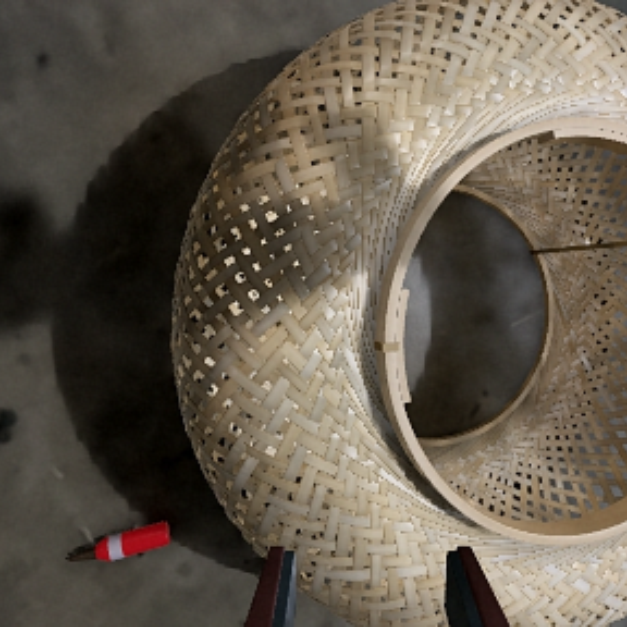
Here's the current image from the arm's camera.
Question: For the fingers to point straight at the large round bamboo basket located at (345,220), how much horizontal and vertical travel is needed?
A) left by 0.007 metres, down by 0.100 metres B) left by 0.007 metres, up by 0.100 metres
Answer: B) left by 0.007 metres, up by 0.100 metres

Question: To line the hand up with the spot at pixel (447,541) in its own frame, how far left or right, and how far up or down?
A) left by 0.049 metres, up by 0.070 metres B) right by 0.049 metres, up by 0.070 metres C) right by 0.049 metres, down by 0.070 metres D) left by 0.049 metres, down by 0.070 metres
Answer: C) right by 0.049 metres, down by 0.070 metres

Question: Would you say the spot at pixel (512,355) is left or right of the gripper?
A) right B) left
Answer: A) right

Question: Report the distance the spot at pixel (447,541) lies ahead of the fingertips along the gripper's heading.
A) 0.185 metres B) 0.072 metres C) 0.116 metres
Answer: C) 0.116 metres

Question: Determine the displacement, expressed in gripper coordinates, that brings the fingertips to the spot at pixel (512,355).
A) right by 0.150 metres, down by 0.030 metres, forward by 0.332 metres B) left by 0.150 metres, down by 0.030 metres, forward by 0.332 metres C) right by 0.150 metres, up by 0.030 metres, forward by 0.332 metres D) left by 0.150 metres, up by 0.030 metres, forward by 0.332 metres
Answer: A) right by 0.150 metres, down by 0.030 metres, forward by 0.332 metres

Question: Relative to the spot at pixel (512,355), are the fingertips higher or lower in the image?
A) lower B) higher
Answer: A) lower

